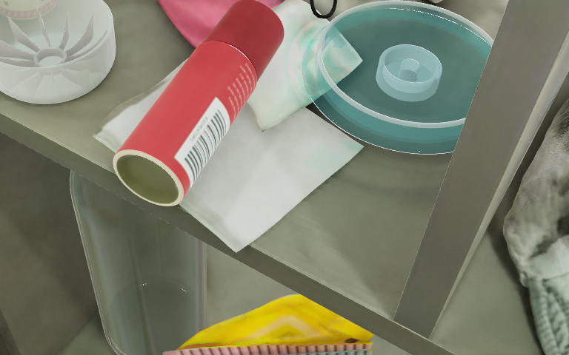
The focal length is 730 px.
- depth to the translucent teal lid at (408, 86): 38.4 cm.
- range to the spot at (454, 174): 23.3 cm.
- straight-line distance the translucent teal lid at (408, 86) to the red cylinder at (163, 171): 14.1 cm.
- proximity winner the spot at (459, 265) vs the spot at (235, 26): The spot at (459, 265).
